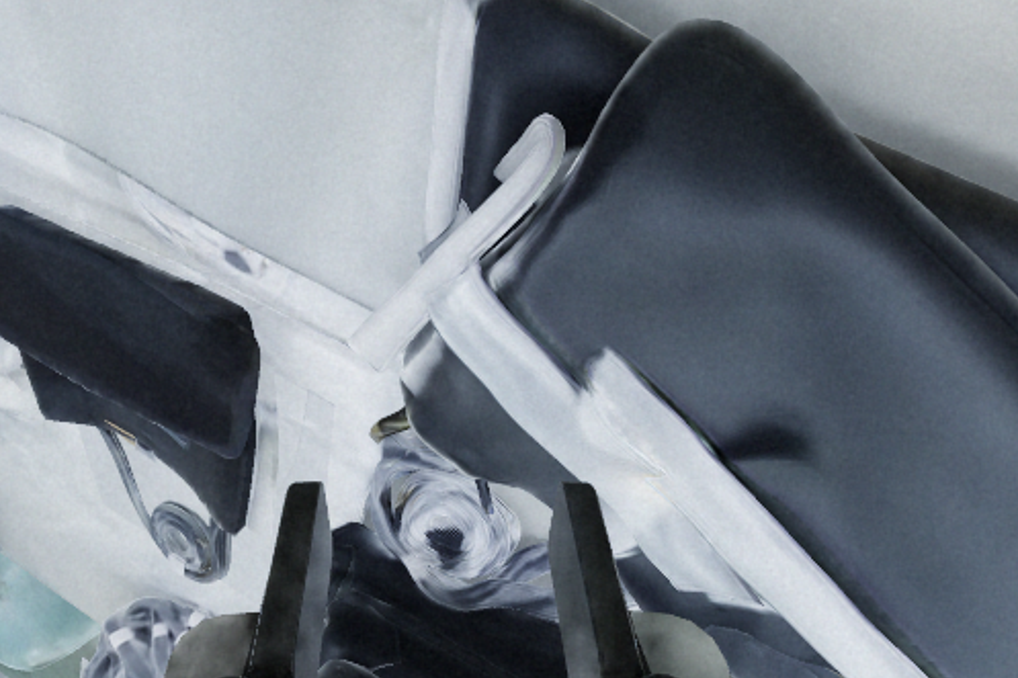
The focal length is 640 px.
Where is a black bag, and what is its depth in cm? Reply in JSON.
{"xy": [894, 386], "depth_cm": 22.9}
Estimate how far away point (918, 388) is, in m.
0.225
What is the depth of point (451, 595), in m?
0.520
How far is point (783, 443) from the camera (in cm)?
26.6
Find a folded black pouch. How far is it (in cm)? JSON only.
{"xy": [158, 373], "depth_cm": 52.3}
